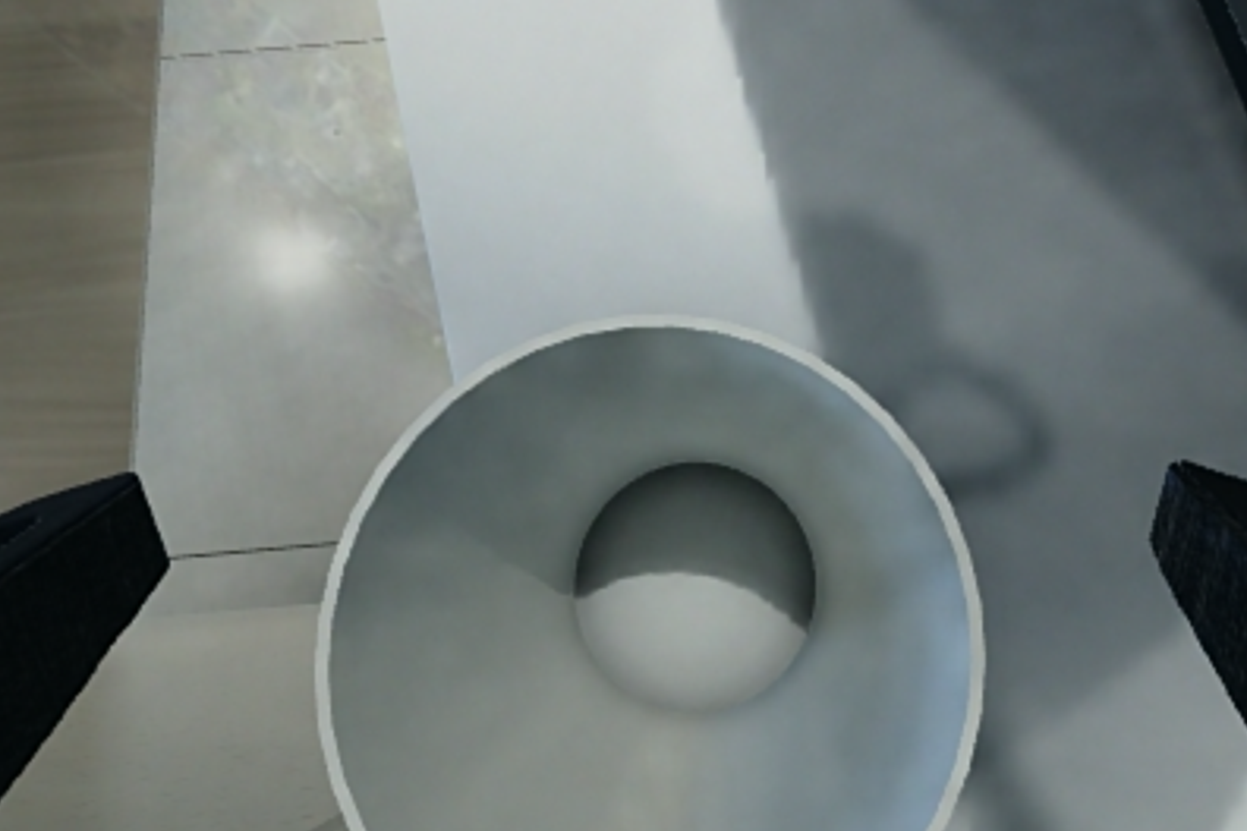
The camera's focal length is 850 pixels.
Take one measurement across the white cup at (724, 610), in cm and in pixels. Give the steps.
Real size ≈ 7.7 cm
Endpoints: (321, 610), (982, 610)
Size in the image = 982 − 321 = 661 px
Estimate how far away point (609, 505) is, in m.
0.19
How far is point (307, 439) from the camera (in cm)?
94.5
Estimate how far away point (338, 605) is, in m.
0.10
